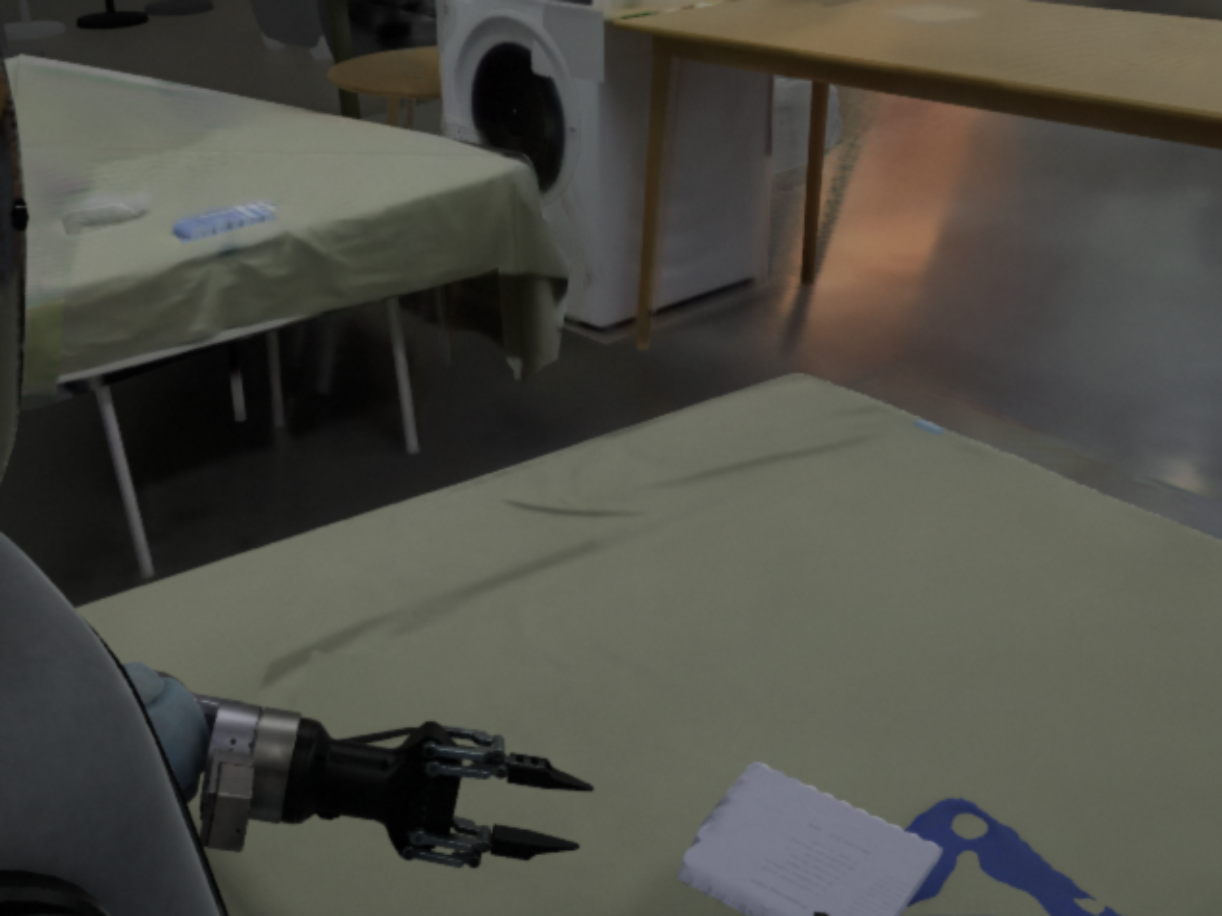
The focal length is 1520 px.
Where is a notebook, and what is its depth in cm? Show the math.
Location: (838, 847)
Edge pixels: (708, 814), (902, 911)
Size in the image = √((902 - 708)² + (911 - 814)²) = 217 px
True size ≈ 14.7 cm
Depth = focal length · true size / size in the image = 1520 · 14.7 / 217 = 103.0 cm
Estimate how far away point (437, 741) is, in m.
0.99
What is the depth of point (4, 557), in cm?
57.2
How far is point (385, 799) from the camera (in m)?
1.00
